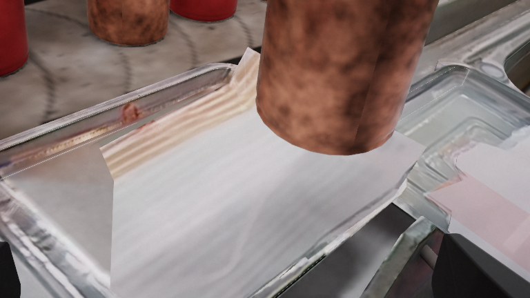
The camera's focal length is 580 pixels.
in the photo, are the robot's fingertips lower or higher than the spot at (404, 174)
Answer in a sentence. In the photo, the robot's fingertips appear lower than the spot at (404, 174).
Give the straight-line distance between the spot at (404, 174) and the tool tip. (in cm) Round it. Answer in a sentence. The gap between the jaw tips and the spot at (404, 174) is about 32 cm.
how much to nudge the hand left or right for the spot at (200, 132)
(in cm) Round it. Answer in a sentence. Seen from the wrist camera, the spot at (200, 132) is offset from the fingertips by 4 cm left.
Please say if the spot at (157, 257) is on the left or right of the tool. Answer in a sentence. In the photo, the spot at (157, 257) is found to the left of the gripper.
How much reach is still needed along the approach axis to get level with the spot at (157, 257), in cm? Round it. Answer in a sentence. Measured along the approach axis, the fingertips are short of the spot at (157, 257) by 18 cm.
